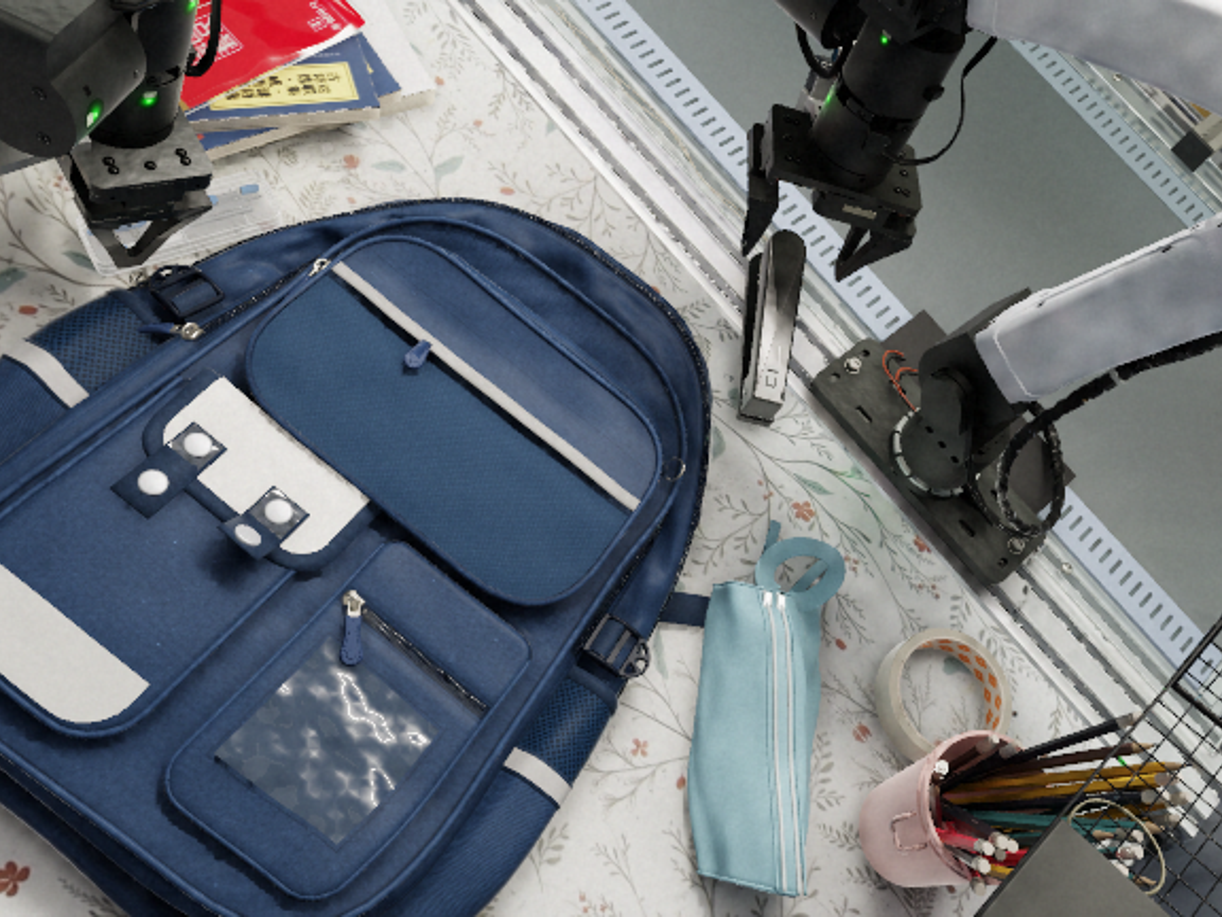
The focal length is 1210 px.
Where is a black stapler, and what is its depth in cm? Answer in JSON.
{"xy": [760, 321], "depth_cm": 85.3}
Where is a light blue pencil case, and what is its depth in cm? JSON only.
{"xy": [743, 773], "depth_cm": 71.1}
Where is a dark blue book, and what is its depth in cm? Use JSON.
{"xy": [276, 98], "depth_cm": 80.2}
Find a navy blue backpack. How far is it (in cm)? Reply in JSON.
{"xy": [153, 650], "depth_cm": 61.9}
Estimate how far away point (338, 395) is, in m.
0.713
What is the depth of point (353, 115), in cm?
82.2
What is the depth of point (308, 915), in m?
0.604
